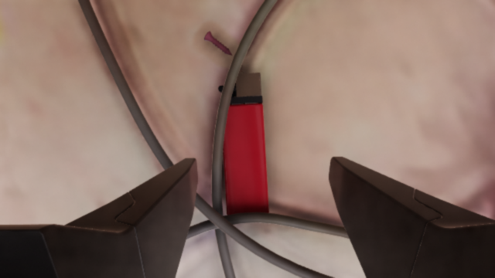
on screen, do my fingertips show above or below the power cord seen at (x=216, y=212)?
The fingertips appear above the power cord seen at (x=216, y=212) in the camera image.
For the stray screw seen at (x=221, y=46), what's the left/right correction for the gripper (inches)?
0.8 in to the left, more or less.
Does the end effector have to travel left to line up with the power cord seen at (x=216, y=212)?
yep
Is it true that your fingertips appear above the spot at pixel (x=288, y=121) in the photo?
Nope.
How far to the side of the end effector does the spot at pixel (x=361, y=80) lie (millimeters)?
That's 61 mm to the right.
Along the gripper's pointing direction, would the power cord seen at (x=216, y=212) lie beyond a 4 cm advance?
nope
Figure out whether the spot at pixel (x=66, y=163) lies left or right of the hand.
From what I can see, left.
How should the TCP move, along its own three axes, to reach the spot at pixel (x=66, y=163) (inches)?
In the gripper's frame, the offset from the fingertips to the spot at pixel (x=66, y=163) is 4.4 in to the left, 1.0 in down and 2.1 in forward.
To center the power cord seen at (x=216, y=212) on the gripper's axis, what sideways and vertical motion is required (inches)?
It's 0.9 in to the left and 1.4 in down.
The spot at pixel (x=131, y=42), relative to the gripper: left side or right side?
Hmm, left.
